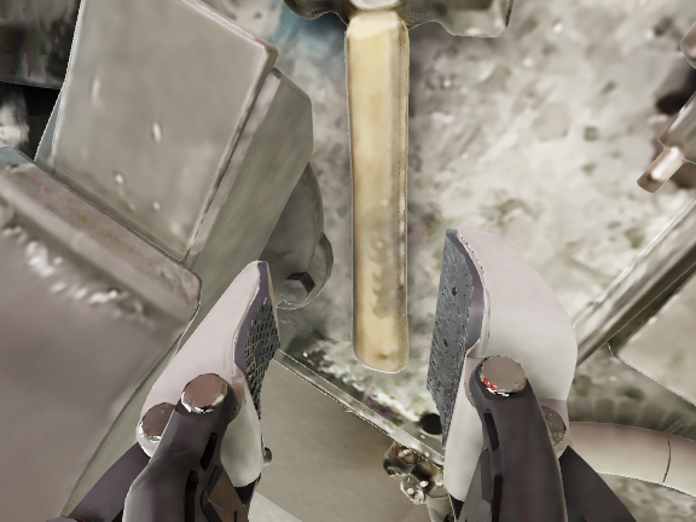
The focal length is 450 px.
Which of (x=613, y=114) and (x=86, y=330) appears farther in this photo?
(x=613, y=114)

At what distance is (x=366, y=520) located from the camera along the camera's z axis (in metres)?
1.520

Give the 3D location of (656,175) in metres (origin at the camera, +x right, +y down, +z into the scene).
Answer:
(0.108, -0.030, 0.156)

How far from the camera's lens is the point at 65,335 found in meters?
0.137

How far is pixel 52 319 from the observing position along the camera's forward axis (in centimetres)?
13.7

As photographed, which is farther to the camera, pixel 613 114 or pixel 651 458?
pixel 651 458

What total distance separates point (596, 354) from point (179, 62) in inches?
8.51

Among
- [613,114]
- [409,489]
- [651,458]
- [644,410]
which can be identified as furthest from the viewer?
[409,489]

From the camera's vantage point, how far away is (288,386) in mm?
1400

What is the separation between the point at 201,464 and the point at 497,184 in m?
0.168

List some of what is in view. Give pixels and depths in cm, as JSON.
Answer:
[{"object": "hammer", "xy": [380, 80], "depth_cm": 17.9}]

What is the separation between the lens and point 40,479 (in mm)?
133

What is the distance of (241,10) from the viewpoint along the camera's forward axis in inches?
8.14

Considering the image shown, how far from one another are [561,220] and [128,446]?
0.193m

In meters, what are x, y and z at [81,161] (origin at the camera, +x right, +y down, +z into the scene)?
(-0.085, -0.032, 0.147)

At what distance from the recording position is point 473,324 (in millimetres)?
84

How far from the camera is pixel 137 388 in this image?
0.137 m

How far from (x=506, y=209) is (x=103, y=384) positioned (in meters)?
0.169
